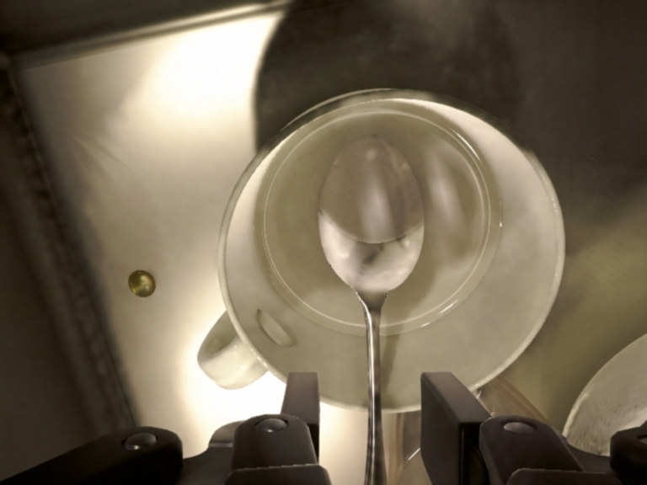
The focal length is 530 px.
Where does the spot at [547, 197] sit laterally compared with the fingertips?
A. right by 0.057 metres B. left by 0.057 metres
=> A
Along the gripper's pointing direction, how far is the fingertip plane from the spoon at [368, 271]?
A. 0.150 metres B. 0.291 metres C. 0.078 metres
=> C
If you want to line up with the spot at [243, 317], is it a left or a right move?
A. right B. left
=> B
